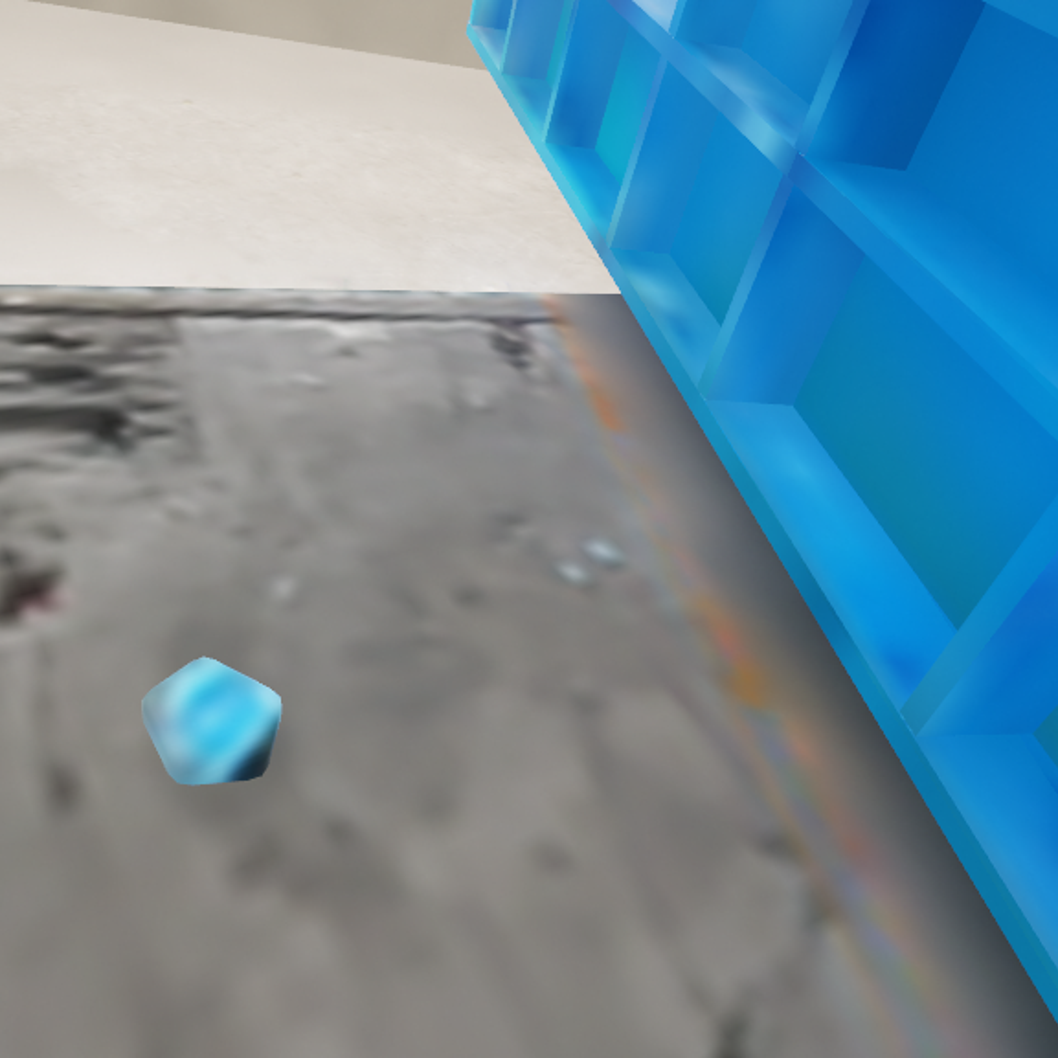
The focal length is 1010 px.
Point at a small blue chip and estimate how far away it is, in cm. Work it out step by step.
Location: (221, 717)
Endpoints: (143, 720), (281, 720)
Span in the image = 281 - 143 = 138 px
Physical span ≈ 1.6 cm
Depth = focal length * physical span / span in the image = 1010 * 1.6 / 138 = 11.7 cm
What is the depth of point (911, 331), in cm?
13.7
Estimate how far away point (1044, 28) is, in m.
0.097
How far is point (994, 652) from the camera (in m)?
0.103
